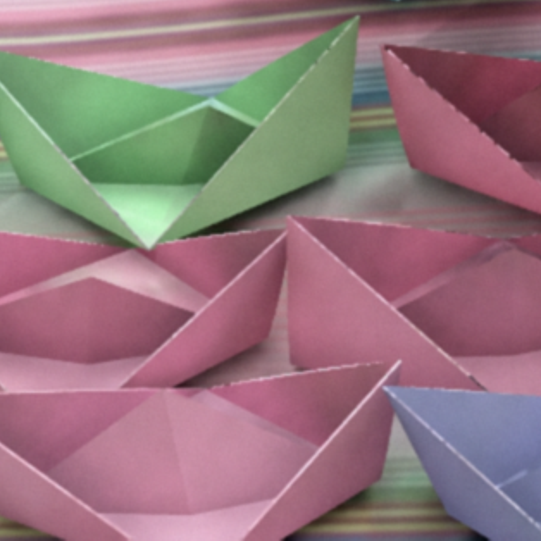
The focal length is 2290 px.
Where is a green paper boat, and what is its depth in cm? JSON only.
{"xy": [157, 136], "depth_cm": 39.8}
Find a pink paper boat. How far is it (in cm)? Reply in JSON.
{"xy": [116, 481], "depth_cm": 33.7}
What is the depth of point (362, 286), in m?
0.349
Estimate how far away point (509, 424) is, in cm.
33.7
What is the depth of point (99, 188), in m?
0.408
